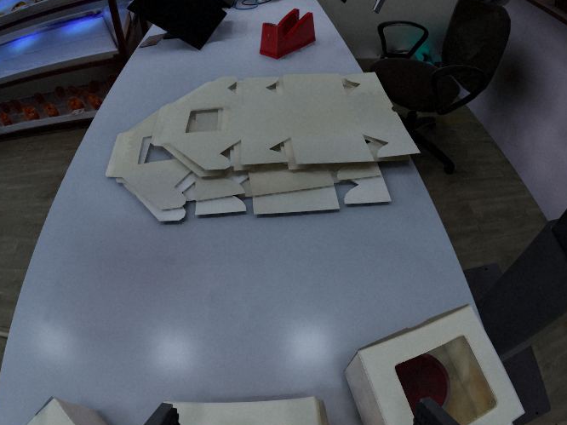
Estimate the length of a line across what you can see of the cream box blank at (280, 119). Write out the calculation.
True span ≈ 44.2 cm
Endpoints: (165, 125), (397, 113)
Span in pixels = √((397 − 165)² + (125 − 113)²) = 232 px
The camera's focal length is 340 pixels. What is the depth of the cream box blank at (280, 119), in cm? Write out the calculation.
Distance = focal length × true span ÷ span in pixels = 340 × 44.2 ÷ 232 = 64.8 cm
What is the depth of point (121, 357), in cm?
33.1
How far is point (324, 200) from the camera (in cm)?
49.3
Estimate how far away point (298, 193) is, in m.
0.503
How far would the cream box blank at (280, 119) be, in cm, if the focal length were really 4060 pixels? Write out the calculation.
Distance = focal length × true span ÷ span in pixels = 4060 × 44.2 ÷ 232 = 773.5 cm
